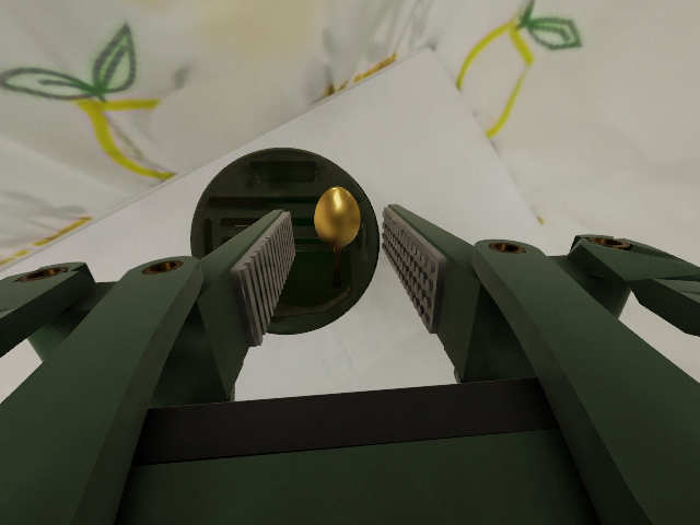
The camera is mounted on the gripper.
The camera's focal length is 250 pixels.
The distance between the camera and the gold spoon at (x=338, y=221) comes out to 15 centimetres.
Looking through the camera, the point at (x=272, y=187) is about 19 centimetres away.
Measured from the camera, the point at (x=593, y=240) is 5 centimetres away.
Measured from the camera, the point at (x=521, y=407) is 2 centimetres away.
From the gold spoon at (x=338, y=221) to the point at (x=272, y=187) it is 8 centimetres.
The point at (x=536, y=399) and the point at (x=406, y=256) sit about 6 centimetres from each other.
